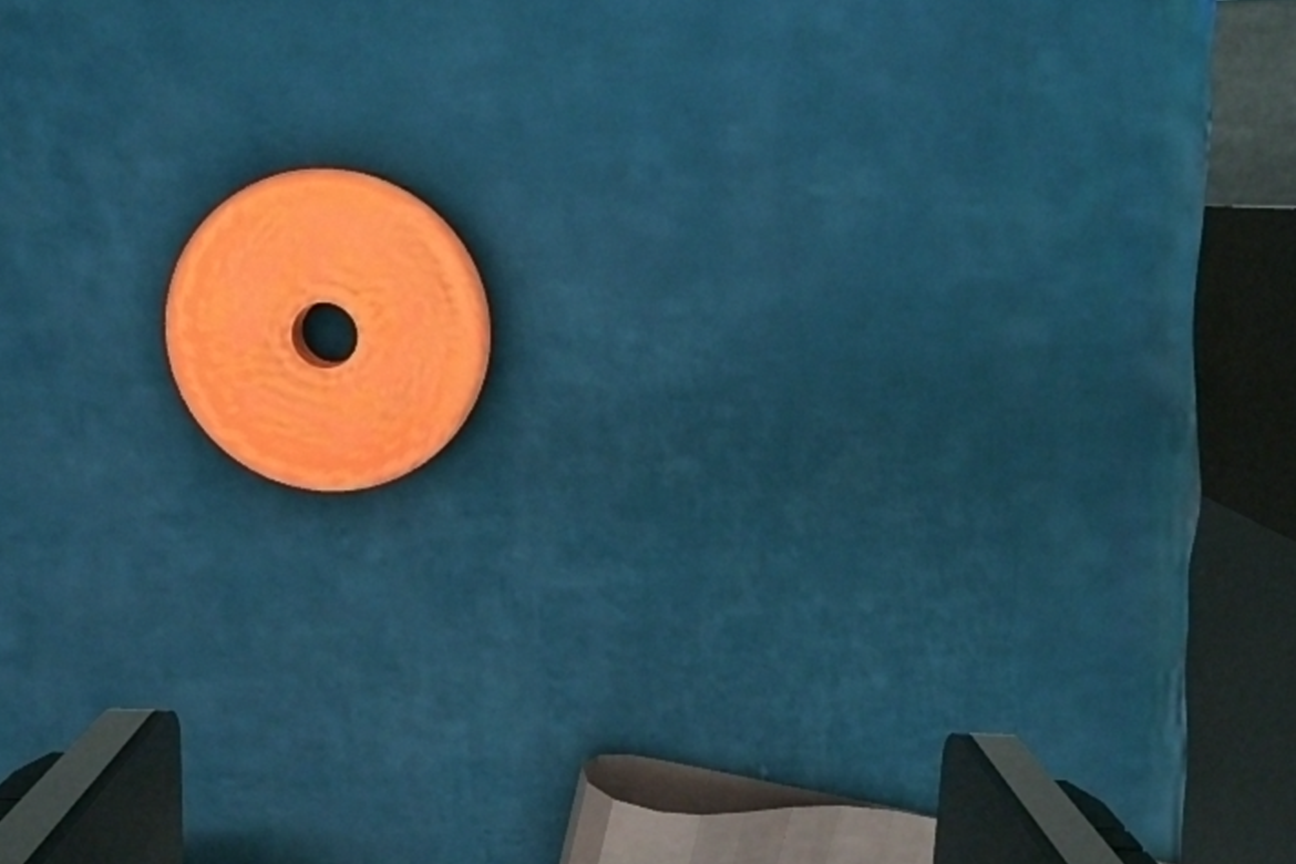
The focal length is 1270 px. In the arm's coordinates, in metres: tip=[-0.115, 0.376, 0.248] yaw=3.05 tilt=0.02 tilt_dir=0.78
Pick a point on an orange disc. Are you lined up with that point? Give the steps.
Orange disc: at (259, 369)
Going straight down, the gripper lands at: (582, 435)
Offset right in the image ≈ -0.087 m
Offset up in the image ≈ 0.017 m
Image right, in the arm's axes = (cos(yaw), sin(yaw)) = (cos(3.05), sin(3.05)) = (-0.996, 0.091)
Image up, in the arm's axes = (-sin(yaw), cos(yaw)) = (-0.091, -0.996)
Move = offset right · image right + offset up · image up = -0.087 · (-0.996, 0.091) + 0.017 · (-0.091, -0.996) = (0.085, -0.025) m
Target = tip + move = (-0.115, 0.376) + (0.085, -0.025) = (-0.030, 0.351) m
Distance to move = √(0.085² + (-0.025)²) = 0.089 m
Lined up (within 0.02 m)? 0.089 ≥ 0.02, so no
